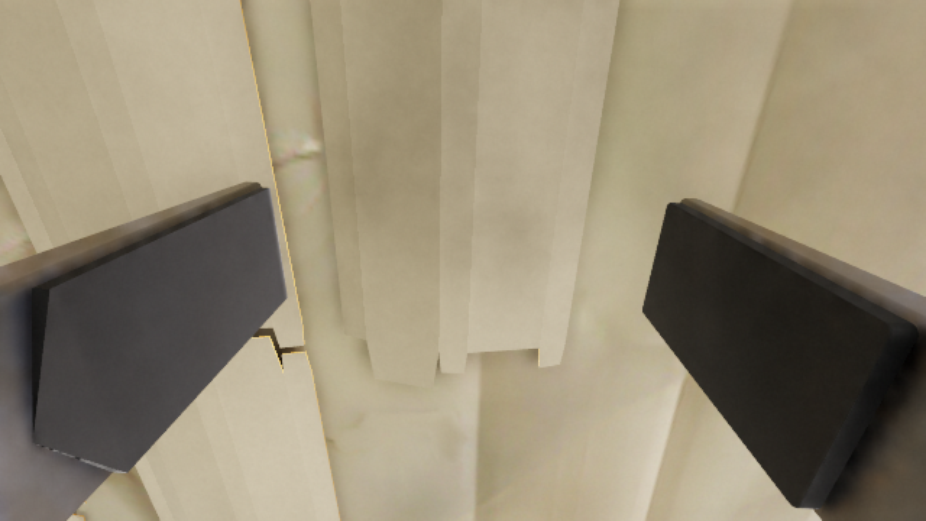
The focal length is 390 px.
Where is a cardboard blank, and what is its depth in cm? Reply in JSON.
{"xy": [415, 217], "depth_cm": 12.2}
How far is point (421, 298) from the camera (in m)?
0.132
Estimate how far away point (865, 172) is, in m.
0.120
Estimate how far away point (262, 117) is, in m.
0.118
